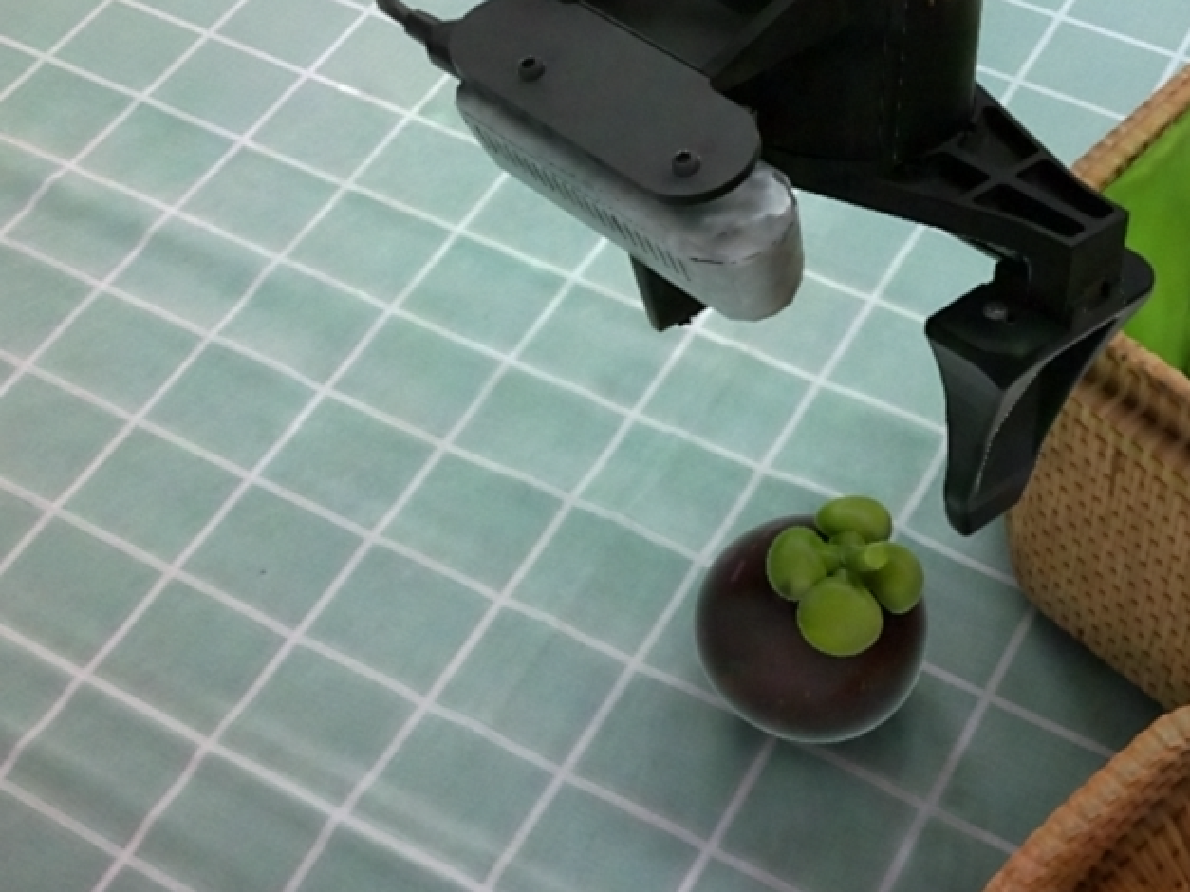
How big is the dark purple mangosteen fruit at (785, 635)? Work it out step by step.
Real size ≈ 6.4 cm
Edges: (700, 663), (922, 592)
Apparent size = √((922 - 700)² + (663 - 592)²) = 233 px
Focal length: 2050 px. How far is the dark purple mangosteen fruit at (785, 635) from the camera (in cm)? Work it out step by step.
Distance from the camera = focal length · real size / apparent size = 2050 · 6.4 / 233 = 56.3 cm
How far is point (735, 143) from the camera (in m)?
0.377
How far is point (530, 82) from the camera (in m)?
0.399
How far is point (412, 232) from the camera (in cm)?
70.7
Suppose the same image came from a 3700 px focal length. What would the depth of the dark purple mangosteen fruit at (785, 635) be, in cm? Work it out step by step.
Distance from the camera = focal length · real size / apparent size = 3700 · 6.4 / 233 = 101.6 cm
